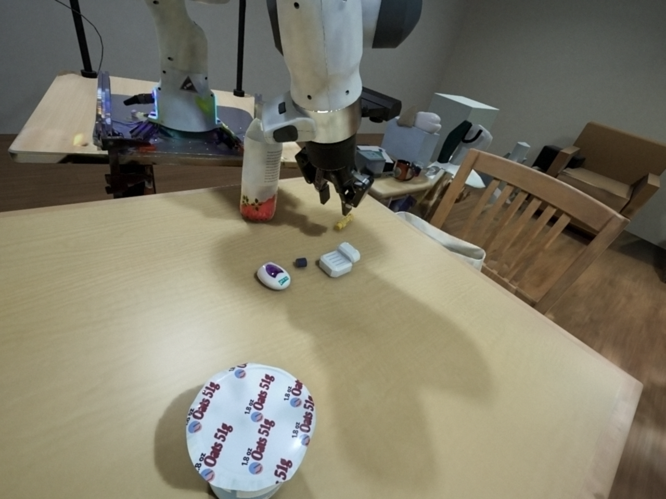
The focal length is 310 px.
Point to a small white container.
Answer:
[274,280]

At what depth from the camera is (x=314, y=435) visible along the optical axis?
0.318 metres

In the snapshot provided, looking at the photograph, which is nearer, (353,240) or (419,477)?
(419,477)

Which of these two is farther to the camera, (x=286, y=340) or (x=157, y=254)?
(x=157, y=254)

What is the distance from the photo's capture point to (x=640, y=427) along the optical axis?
135.5cm

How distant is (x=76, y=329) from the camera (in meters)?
0.353

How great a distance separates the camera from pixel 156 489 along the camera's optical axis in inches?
10.18

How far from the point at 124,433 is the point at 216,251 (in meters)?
0.279

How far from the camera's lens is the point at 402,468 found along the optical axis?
1.021 feet

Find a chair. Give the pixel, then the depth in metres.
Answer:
[588,207], 0.855 metres

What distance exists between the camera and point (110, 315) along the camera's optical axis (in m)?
0.377

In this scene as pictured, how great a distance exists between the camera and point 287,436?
236 millimetres

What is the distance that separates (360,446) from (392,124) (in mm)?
2222

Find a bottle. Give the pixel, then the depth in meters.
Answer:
[260, 174], 0.544 meters

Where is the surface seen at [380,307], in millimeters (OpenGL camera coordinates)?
(73, -91, -487)

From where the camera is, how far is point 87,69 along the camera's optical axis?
1.136m

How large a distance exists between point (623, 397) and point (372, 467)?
15.76 inches

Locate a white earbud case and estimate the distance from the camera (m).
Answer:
[342, 260], 0.529 m

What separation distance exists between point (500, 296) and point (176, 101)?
862 mm

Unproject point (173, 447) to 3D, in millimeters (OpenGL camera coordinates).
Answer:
(-144, -179, -284)

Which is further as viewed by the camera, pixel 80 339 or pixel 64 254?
pixel 64 254
